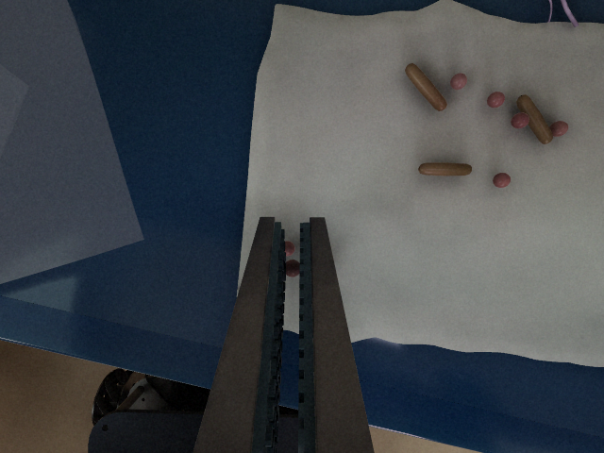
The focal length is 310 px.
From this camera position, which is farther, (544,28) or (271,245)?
(544,28)

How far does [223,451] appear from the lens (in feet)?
0.165

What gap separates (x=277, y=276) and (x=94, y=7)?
0.142m

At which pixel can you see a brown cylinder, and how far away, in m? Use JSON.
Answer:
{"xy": [534, 115], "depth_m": 0.124}

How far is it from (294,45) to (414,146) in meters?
0.066

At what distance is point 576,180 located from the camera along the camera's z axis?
0.428ft

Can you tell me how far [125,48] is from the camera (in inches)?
5.10

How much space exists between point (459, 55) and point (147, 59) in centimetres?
13.1

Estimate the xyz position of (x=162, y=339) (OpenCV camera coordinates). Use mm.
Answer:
(-61, 49, 134)

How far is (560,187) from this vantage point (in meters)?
0.131

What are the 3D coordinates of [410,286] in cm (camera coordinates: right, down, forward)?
(4.6, 2.6, 13.1)

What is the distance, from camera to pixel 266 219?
0.310ft

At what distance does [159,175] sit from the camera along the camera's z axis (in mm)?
131

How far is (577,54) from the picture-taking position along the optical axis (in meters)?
0.129

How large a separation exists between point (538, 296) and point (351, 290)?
0.265 ft

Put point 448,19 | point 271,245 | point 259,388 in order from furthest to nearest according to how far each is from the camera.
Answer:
point 448,19 → point 271,245 → point 259,388

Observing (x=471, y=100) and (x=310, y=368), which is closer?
(x=310, y=368)

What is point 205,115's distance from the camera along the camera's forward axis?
0.429 feet
